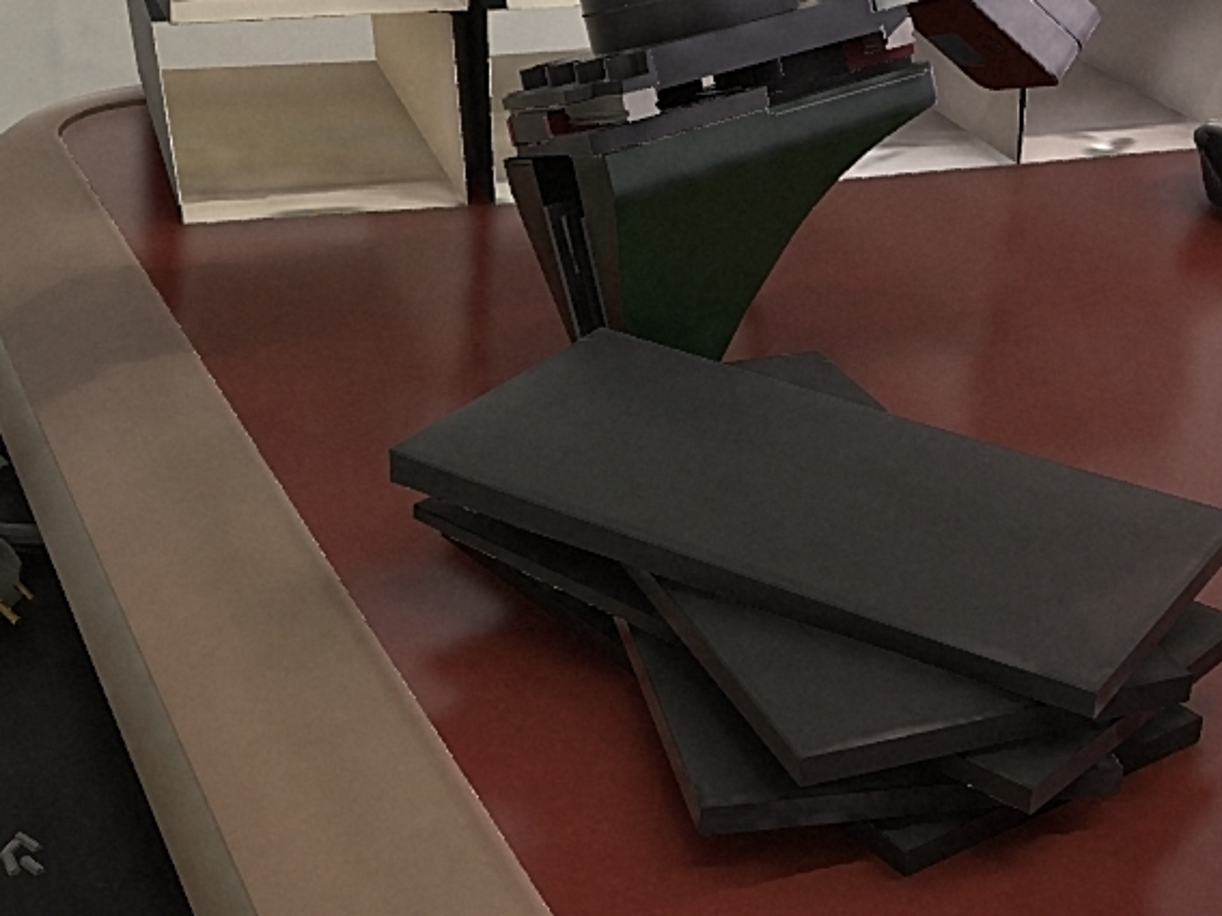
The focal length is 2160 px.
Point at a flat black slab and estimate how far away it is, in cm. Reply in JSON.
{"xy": [641, 468], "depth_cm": 48.5}
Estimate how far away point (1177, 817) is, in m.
0.450
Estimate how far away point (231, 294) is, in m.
0.692
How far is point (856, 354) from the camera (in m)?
0.666
